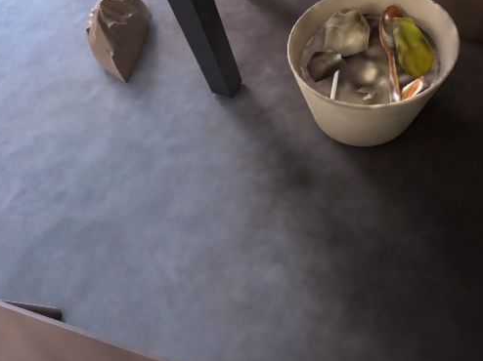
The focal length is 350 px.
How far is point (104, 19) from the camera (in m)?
0.70
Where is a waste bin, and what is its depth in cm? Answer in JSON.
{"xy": [436, 20], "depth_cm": 47.2}
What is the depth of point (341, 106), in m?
0.43
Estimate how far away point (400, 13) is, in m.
0.50
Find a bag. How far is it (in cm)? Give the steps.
Location: (106, 37)
Opposite edges: (86, 21), (143, 44)
Apparent size = sqrt((143 - 86)^2 + (44 - 21)^2) = 61 px
Actual size ≈ 12.5 cm
Distance = focal length * actual size / apparent size = 350 * 12.5 / 61 = 71.7 cm
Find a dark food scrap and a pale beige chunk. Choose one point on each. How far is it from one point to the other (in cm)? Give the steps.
Dark food scrap: pixel (325, 60), depth ≈ 49.4 cm
Pale beige chunk: pixel (351, 32), depth ≈ 49.1 cm
Gap in the image plane ≈ 5.2 cm
Depth gap = 49.4 - 49.1 = 0.3 cm
Straight-line distance = sqrt(gap in the image plane^2 + depth gap^2) = sqrt(5.2^2 + 0.3^2) = 5.2 cm
